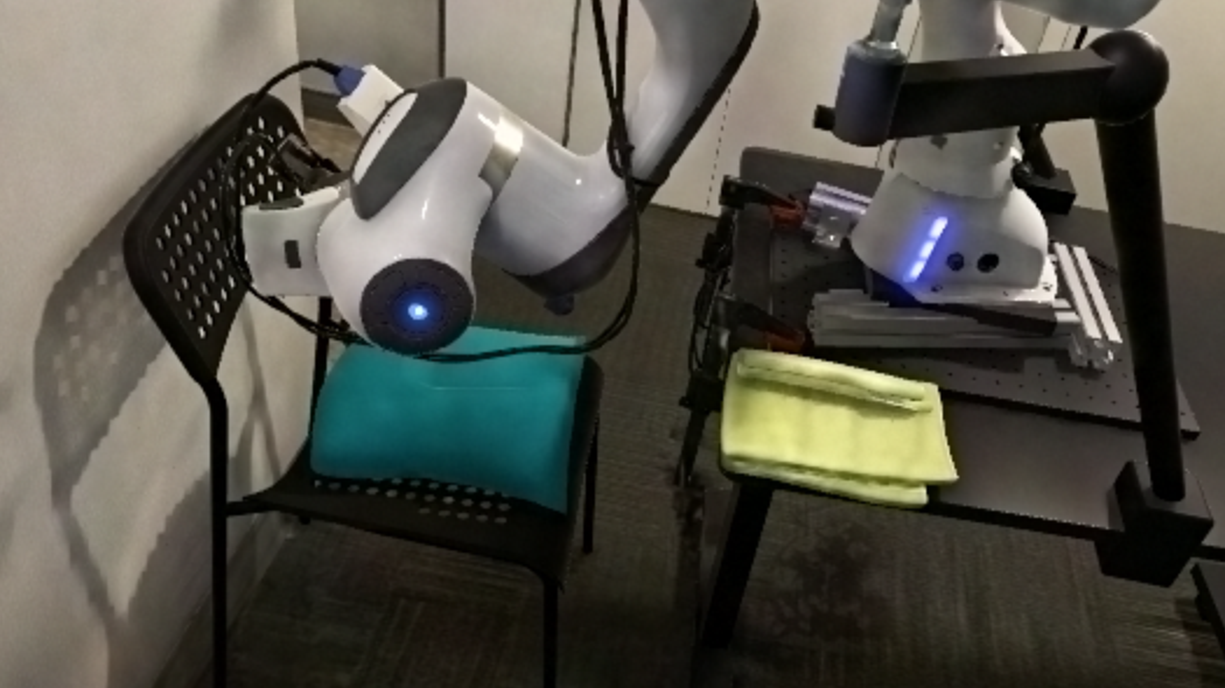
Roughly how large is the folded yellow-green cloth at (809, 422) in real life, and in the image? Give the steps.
Real size ≈ 21.3 cm
Edge pixels: (723, 404), (949, 453)
Apparent size = √((949 - 723)² + (453 - 404)²) = 231 px
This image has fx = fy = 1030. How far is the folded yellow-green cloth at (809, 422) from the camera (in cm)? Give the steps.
Depth = focal length × real size / apparent size = 1030 × 21.3 / 231 = 95.0 cm
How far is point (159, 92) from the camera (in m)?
1.060
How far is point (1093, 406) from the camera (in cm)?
105.5
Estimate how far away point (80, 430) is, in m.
1.047
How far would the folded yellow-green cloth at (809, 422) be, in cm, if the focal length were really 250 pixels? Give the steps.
Depth = focal length × real size / apparent size = 250 × 21.3 / 231 = 23.1 cm
